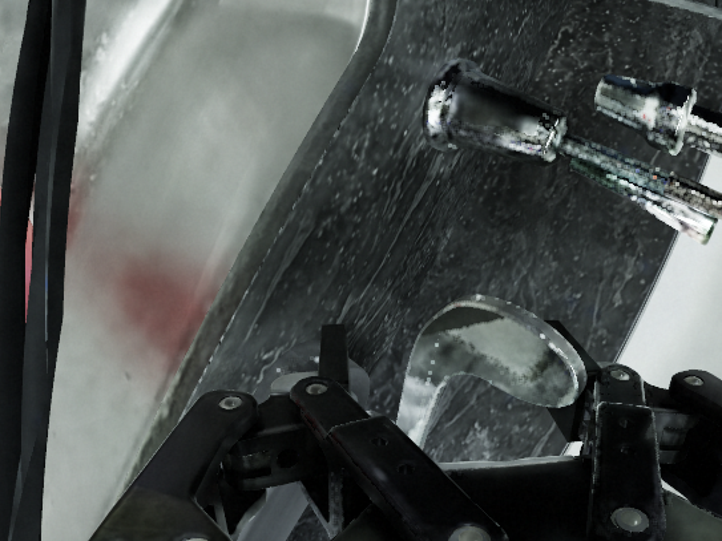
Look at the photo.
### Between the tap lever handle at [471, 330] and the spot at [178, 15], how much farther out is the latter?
around 10.6 centimeters

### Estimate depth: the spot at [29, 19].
around 8.1 centimeters

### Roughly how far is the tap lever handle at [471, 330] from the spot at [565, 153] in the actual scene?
around 9.9 centimeters

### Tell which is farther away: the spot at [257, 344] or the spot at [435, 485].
the spot at [257, 344]

